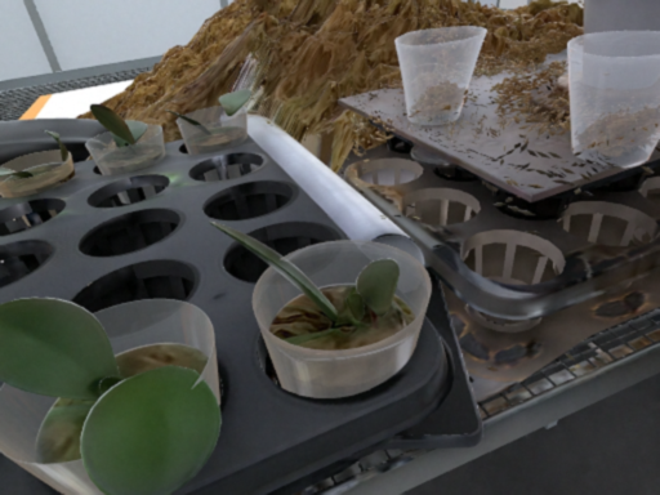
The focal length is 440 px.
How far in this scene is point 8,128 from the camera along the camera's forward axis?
0.758m

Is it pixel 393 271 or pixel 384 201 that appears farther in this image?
pixel 384 201

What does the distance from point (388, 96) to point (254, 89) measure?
8.62 inches

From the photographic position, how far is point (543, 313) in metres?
0.278

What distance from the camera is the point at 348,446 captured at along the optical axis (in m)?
0.166

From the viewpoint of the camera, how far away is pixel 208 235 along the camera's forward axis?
11.96 inches

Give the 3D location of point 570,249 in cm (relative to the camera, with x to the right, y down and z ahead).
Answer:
(17.0, 0.1, 31.1)

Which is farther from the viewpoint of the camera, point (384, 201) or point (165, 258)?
point (384, 201)

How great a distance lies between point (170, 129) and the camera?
660 mm

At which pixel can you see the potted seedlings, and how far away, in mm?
(45,175), 418 mm

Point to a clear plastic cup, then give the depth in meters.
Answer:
[431, 54], 0.357 meters

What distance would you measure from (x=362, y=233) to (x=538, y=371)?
0.494ft

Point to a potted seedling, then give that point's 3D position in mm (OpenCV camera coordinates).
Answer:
(307, 304), at (-11, 28, 214)

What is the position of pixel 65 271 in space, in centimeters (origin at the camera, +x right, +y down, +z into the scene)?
(-17.1, 1.5, 28.5)

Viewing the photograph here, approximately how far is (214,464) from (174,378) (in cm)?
3.3

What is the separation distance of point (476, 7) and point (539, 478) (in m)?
0.847

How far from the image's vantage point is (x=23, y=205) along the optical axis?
1.324ft

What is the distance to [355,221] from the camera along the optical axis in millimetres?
330

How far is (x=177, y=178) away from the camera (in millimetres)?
409

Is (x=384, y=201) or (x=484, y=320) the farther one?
(x=384, y=201)
